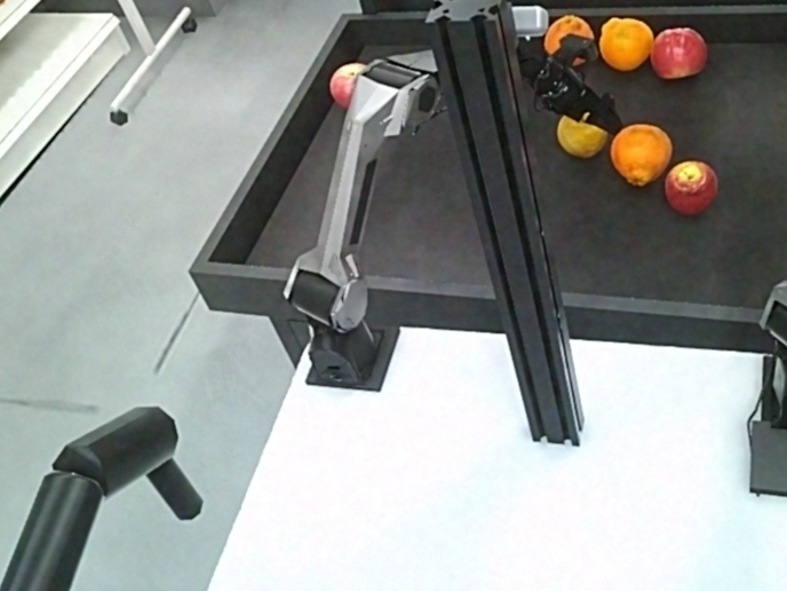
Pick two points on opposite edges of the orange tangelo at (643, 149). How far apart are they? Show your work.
Actual size ≈ 9.4 cm
Endpoints: (620, 172), (662, 131)
Size in pixels = √((662 - 620)² + (172 - 131)²) = 59 px
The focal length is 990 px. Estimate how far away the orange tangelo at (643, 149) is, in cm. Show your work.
Depth = focal length × actual size / size in pixels = 990 × 9.4 / 59 = 157.7 cm
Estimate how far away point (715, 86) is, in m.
1.79
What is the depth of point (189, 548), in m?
2.15
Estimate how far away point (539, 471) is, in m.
1.21
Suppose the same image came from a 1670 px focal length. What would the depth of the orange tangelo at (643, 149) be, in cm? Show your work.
Depth = focal length × actual size / size in pixels = 1670 × 9.4 / 59 = 266.1 cm
